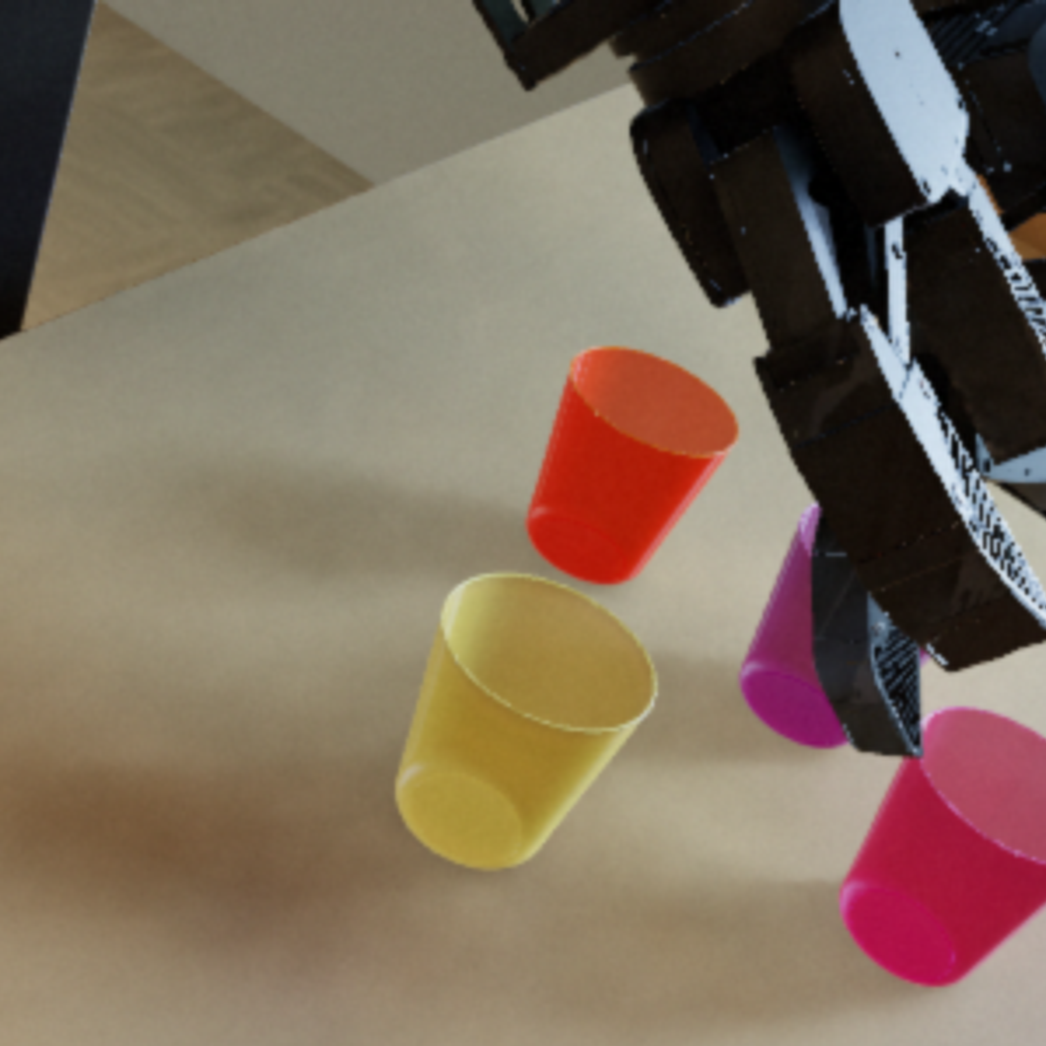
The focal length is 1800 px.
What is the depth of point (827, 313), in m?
0.361
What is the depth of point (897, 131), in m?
0.374
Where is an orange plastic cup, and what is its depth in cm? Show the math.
Location: (641, 449)
Edges: (539, 556), (679, 367)
Apparent size = sqrt((679 - 539)^2 + (556 - 367)^2) = 235 px
Actual size ≈ 10.4 cm
Depth = focal length * actual size / apparent size = 1800 * 10.4 / 235 = 79.7 cm
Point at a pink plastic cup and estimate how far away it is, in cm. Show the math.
Location: (911, 911)
Edges: (916, 984), (1041, 735)
Apparent size = sqrt((1041 - 916)^2 + (984 - 735)^2) = 279 px
Actual size ≈ 10.4 cm
Depth = focal length * actual size / apparent size = 1800 * 10.4 / 279 = 67.1 cm
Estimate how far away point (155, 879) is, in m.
0.581
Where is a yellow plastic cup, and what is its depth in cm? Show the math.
Location: (526, 760)
Edges: (490, 870), (566, 585)
Apparent size = sqrt((566 - 490)^2 + (870 - 585)^2) = 295 px
Actual size ≈ 10.3 cm
Depth = focal length * actual size / apparent size = 1800 * 10.3 / 295 = 62.8 cm
